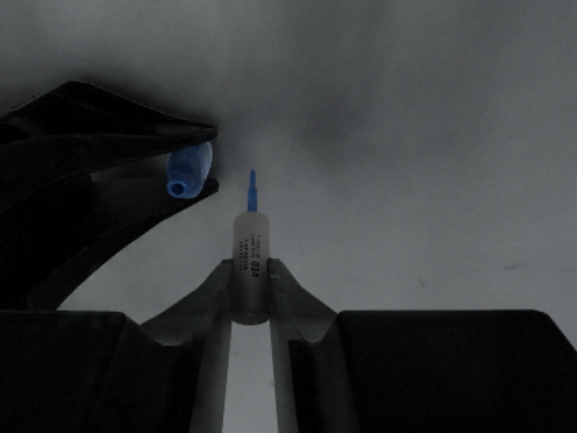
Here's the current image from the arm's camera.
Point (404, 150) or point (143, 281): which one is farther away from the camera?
point (143, 281)

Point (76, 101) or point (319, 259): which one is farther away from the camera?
point (319, 259)

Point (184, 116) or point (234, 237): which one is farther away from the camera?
point (184, 116)

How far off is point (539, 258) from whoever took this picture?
approx. 28.8 cm

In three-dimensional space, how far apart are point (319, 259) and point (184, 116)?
approx. 14.5 cm

